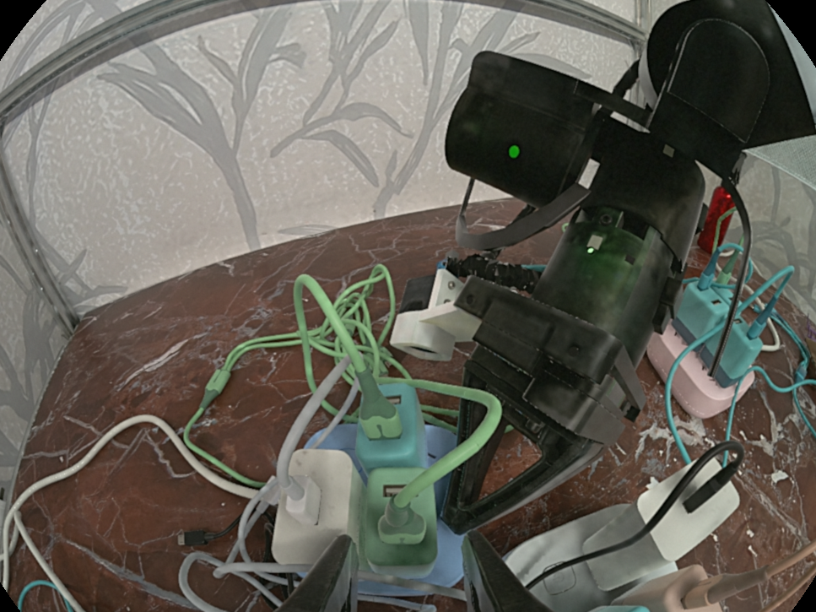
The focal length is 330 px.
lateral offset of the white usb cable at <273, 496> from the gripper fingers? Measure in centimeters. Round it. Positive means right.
-7

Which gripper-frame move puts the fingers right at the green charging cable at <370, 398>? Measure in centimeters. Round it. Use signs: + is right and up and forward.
[-1, 3, 4]

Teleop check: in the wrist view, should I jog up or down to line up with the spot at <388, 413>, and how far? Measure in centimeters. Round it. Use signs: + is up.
3

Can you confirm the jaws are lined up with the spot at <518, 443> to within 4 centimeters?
no

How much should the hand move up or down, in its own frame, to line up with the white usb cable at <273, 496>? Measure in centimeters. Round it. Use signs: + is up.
-5

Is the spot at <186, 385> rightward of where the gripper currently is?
no

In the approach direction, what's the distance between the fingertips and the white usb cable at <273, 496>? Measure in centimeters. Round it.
7

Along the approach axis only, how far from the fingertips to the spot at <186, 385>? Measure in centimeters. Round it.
17

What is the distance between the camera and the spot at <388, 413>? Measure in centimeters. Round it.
12

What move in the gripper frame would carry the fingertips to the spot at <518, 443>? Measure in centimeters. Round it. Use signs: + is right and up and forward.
[8, -4, 11]

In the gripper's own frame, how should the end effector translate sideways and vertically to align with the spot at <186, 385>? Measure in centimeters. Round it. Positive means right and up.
[-20, -3]

